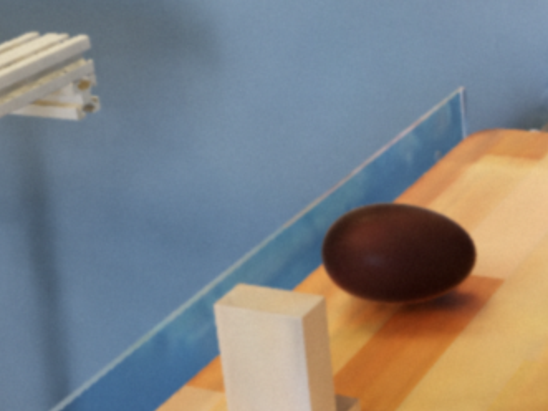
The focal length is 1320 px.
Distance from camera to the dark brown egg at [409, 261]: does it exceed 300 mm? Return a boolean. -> true
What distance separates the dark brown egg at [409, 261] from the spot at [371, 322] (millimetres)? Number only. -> 30
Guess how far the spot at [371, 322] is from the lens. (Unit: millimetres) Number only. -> 502
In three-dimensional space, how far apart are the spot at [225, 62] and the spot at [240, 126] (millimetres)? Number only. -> 42
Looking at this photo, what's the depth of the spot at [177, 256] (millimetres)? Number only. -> 904
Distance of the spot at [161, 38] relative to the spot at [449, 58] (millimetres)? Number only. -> 202
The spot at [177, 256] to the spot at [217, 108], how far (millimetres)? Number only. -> 112
